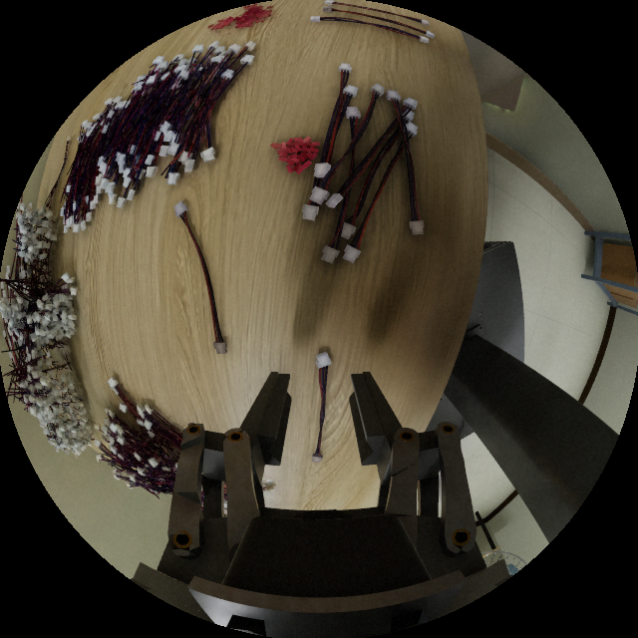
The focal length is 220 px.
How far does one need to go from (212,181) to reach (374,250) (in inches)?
5.05

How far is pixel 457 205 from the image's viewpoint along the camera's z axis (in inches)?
5.19

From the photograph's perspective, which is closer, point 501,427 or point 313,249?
point 313,249

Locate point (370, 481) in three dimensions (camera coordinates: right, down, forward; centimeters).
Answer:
(6.1, 19.5, 21.1)

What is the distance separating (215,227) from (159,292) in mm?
73

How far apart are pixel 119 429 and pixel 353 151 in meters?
0.349

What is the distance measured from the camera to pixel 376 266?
0.146 metres

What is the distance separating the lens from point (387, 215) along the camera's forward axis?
0.136m

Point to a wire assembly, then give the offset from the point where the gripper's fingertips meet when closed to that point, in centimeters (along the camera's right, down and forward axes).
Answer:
(325, 360), offset (0.4, -1.4, 2.1)

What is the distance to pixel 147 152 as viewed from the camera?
0.106 metres

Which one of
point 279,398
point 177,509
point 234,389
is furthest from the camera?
point 234,389

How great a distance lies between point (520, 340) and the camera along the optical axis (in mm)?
499

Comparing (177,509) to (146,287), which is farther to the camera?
(146,287)

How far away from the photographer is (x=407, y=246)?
0.142 metres

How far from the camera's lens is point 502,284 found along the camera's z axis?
454mm

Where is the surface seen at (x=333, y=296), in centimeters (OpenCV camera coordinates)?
(1.0, -1.5, 15.2)

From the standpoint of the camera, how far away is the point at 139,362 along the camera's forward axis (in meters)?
0.169

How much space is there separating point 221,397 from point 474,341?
1.806ft
